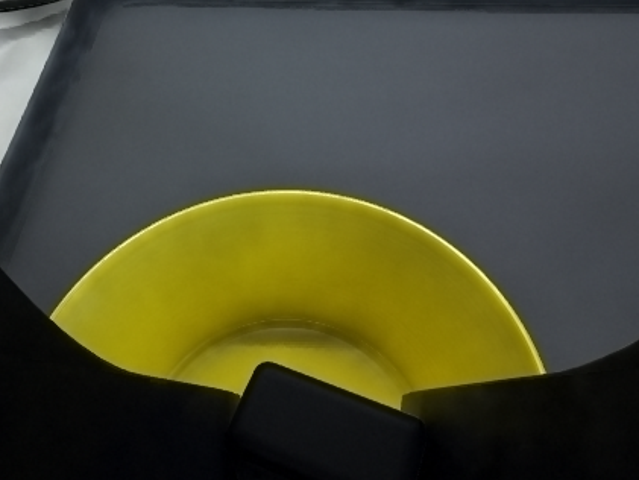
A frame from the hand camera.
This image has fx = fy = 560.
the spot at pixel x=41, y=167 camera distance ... 32.6cm
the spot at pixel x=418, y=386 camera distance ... 24.5cm
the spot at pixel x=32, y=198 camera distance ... 31.3cm
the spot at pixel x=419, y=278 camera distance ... 23.3cm
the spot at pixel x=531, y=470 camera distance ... 5.1cm
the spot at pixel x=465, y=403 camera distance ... 6.8cm
